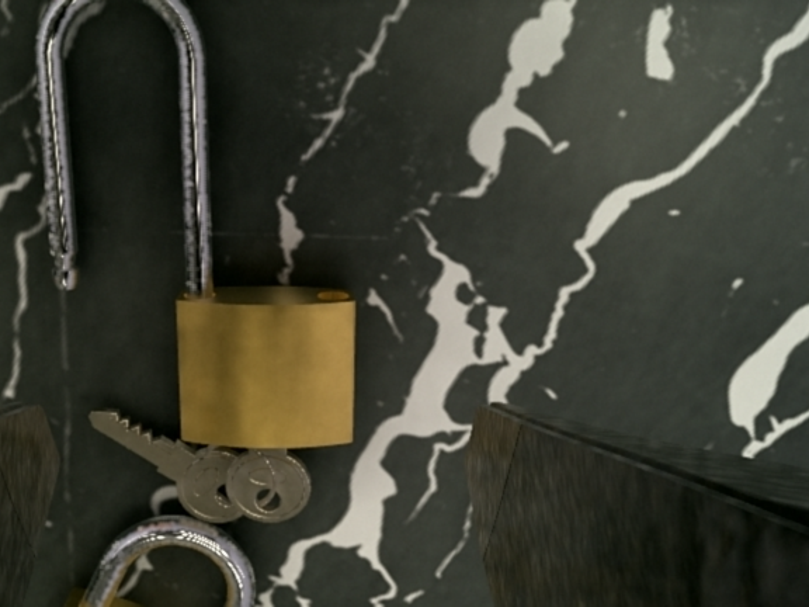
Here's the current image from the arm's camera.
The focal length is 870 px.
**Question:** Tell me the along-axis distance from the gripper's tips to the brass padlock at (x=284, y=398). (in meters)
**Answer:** 0.028 meters.

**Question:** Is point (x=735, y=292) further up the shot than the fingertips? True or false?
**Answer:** True.

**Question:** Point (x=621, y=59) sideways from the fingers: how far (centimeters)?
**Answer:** Right by 5.8 centimeters.

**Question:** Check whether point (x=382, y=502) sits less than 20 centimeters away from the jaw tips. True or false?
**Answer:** True.

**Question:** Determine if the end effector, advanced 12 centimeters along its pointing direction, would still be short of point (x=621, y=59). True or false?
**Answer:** False.

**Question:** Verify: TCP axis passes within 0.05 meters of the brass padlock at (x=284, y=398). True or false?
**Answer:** True.

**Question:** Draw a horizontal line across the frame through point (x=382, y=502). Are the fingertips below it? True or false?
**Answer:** False.

